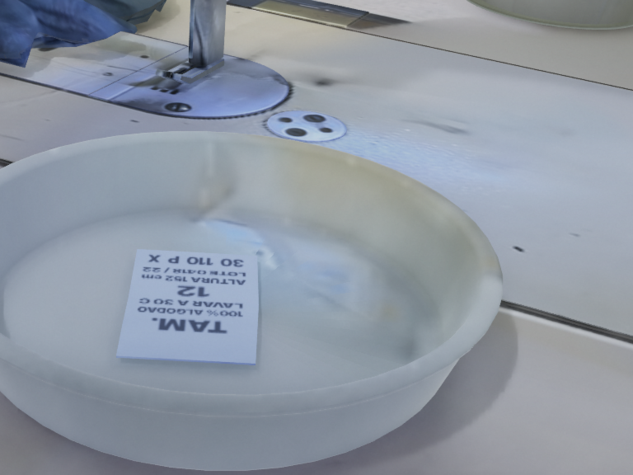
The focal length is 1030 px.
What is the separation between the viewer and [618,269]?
0.252 m

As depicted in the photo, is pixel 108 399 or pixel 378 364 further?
pixel 378 364

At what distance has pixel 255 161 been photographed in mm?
250

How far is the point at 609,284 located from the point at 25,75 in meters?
0.195

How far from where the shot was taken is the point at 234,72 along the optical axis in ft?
1.158

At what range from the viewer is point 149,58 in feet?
1.170

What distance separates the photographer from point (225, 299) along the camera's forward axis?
0.698ft

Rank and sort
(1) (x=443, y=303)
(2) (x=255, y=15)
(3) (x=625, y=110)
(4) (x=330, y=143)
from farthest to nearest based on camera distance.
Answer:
(2) (x=255, y=15) → (3) (x=625, y=110) → (4) (x=330, y=143) → (1) (x=443, y=303)

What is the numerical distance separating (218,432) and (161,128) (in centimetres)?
15.8

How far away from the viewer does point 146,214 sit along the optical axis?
24.6 cm

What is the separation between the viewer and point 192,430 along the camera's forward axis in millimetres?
162

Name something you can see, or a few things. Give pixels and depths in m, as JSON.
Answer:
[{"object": "small white label", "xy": [190, 289], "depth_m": 0.215}, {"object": "white dish", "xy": [390, 261], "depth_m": 0.237}]

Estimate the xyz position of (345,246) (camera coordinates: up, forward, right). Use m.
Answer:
(-0.002, 0.243, 0.007)

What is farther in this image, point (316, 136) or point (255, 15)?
point (255, 15)

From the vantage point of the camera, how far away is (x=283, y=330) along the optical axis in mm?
209

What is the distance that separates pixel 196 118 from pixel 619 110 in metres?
0.149

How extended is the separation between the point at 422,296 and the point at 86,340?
0.072 m

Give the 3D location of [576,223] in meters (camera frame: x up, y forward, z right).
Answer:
(0.004, 0.272, 0.069)
